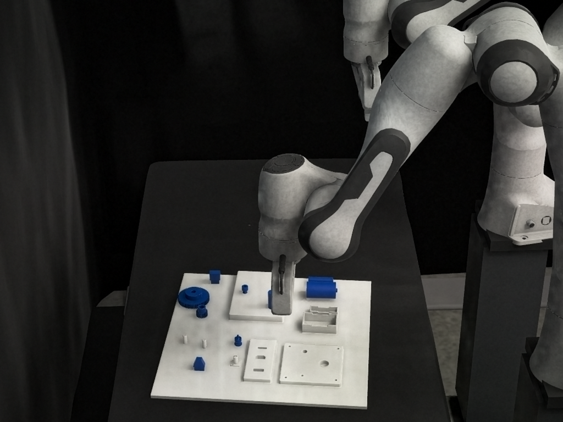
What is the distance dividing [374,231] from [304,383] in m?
0.55

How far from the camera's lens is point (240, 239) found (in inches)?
98.33

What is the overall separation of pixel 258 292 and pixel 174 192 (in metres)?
0.47

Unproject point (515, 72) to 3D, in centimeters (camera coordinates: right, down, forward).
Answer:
(34.0, -20.1, 168.4)

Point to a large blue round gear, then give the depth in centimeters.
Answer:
[184, 297], 229.0 centimeters

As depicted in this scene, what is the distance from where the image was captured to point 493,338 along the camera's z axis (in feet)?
8.53

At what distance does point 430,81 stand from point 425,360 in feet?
1.99

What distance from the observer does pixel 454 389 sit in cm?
330.2

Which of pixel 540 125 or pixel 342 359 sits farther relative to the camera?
pixel 540 125

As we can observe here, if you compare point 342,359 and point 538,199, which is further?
point 538,199

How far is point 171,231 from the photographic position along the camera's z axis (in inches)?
99.50

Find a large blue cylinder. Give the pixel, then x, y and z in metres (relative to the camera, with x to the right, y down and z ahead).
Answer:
(318,287), at (0.073, 0.151, 2.282)

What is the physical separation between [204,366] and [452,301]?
1668mm

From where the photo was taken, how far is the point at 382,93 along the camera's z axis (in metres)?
1.82

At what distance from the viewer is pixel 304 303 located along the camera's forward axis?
90.10 inches

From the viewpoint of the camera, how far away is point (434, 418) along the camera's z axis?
2.01 m

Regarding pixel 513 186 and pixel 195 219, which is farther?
pixel 195 219

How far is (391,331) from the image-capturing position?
7.284ft

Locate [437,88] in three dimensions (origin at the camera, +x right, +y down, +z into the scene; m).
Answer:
(0.239, -0.188, 1.771)
